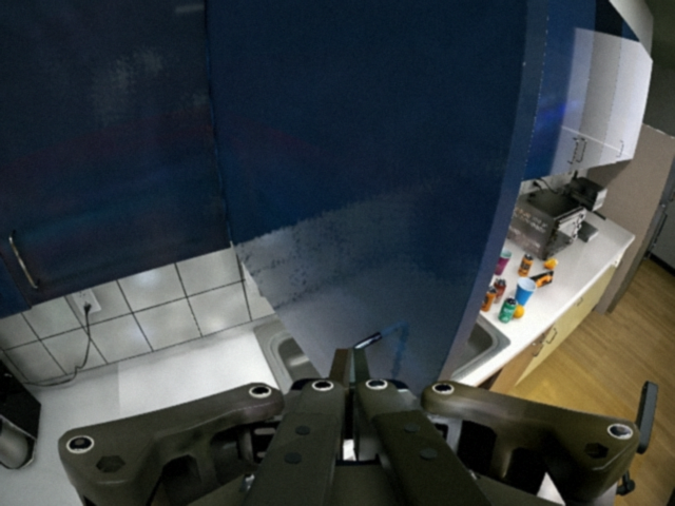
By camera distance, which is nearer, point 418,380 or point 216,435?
point 216,435

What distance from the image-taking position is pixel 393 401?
0.242 ft

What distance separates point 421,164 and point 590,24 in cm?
136.2

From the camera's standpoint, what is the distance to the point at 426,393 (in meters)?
0.077

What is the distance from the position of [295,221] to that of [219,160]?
273mm

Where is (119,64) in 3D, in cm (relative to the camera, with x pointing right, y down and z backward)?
(-30.4, -26.3, -32.1)

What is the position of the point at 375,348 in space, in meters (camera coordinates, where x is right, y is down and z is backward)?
(0.027, 0.067, -0.219)

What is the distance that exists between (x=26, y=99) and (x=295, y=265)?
464mm

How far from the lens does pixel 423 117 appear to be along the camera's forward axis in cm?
12.2

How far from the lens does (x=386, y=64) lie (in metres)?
0.127

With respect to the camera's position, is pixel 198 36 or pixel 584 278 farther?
pixel 584 278

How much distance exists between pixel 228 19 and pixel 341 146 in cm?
25.1

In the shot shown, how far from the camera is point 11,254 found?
0.343 metres

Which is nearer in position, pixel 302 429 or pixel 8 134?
pixel 302 429

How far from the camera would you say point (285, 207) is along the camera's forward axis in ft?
0.928

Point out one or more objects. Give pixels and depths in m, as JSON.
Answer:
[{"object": "blue cup", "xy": [522, 297], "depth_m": 1.190}]

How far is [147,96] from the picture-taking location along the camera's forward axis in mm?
367

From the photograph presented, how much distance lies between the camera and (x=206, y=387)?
0.924m
